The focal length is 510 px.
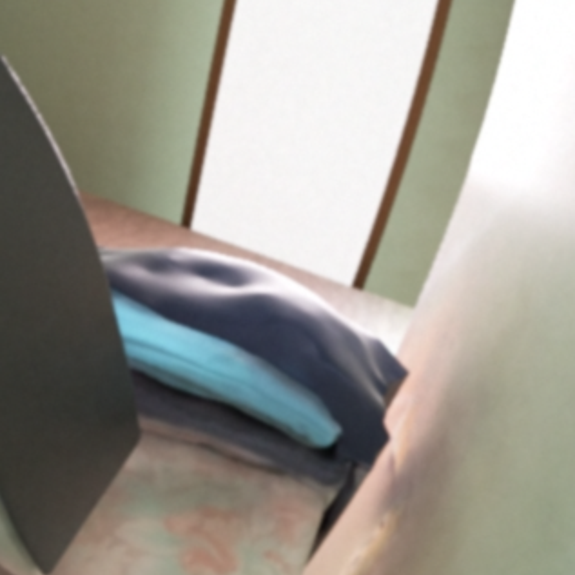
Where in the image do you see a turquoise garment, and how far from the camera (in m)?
(242, 370), 0.337 m

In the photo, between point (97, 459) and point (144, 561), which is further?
point (144, 561)

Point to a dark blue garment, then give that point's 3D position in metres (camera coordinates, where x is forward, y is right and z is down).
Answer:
(280, 336), at (0.369, -0.005, 0.036)

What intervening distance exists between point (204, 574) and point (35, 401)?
0.160 metres

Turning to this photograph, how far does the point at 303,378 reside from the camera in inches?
14.27

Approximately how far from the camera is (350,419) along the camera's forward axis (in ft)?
1.171

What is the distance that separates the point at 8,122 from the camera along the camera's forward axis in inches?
5.87

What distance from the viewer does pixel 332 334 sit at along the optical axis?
405 millimetres

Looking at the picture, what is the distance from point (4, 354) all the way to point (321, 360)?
0.248 metres

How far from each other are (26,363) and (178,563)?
16.8 cm

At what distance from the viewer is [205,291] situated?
1.356ft

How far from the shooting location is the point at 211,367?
1.089 ft

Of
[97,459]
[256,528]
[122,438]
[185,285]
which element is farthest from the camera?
[185,285]

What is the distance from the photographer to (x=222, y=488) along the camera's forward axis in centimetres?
32.4

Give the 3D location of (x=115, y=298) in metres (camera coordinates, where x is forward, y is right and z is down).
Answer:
(0.374, -0.133, 0.009)

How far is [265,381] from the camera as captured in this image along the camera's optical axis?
1.129ft

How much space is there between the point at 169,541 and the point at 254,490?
74 millimetres

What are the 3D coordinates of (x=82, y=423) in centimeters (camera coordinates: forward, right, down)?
(21.3, -9.3, 6.4)

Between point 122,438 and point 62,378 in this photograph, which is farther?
point 122,438
